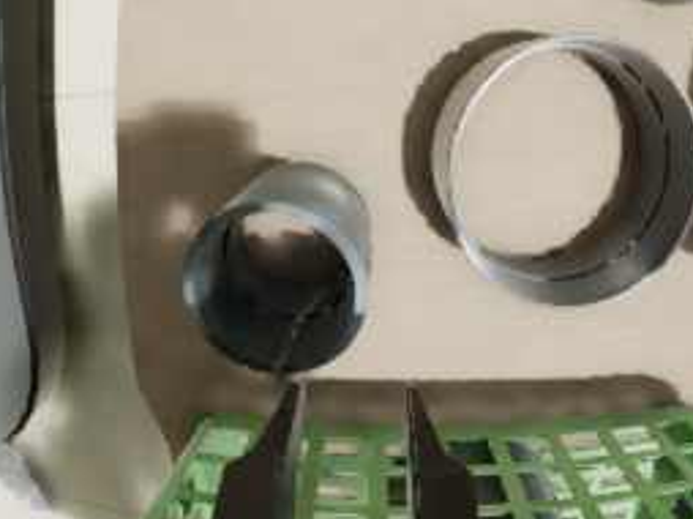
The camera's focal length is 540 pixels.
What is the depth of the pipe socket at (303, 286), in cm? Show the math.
Real size ≈ 5.8 cm
Opposite edges: (225, 207), (354, 337)
Apparent size = √((354 - 225)² + (337 - 207)²) = 183 px
Depth = focal length · real size / apparent size = 540 · 5.8 / 183 = 17.1 cm
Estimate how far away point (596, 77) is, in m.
0.221
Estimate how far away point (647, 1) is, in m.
0.211
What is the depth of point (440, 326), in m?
0.247
